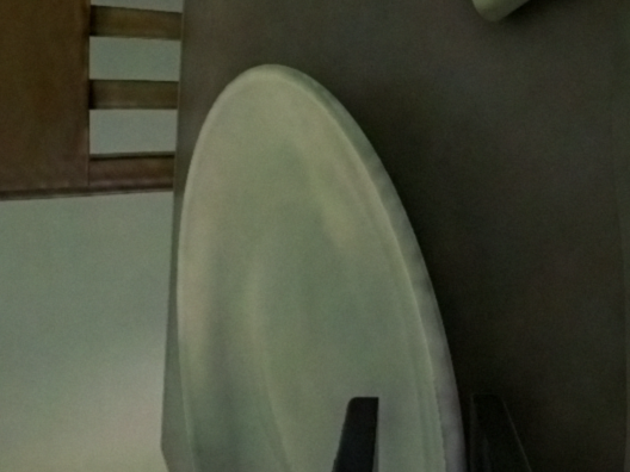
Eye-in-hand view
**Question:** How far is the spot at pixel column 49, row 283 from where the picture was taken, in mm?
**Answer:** 1181 mm

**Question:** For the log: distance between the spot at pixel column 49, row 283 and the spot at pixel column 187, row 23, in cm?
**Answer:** 98.6 cm

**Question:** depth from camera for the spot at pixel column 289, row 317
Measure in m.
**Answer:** 0.190 m

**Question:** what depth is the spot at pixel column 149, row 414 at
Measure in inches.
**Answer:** 54.5 in

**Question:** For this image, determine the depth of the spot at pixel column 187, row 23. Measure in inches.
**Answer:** 13.1 in

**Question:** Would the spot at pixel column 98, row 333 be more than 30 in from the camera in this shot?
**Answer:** yes

